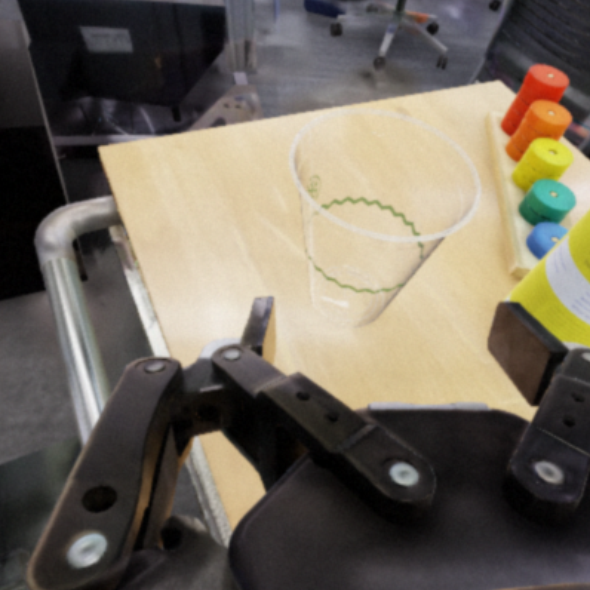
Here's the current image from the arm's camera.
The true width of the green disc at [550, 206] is 0.038 m.
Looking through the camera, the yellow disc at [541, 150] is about 0.329 m away.
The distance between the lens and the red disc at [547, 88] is 0.346 m.
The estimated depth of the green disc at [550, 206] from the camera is 0.310 m.
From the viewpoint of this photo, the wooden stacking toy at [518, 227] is 0.324 m away.
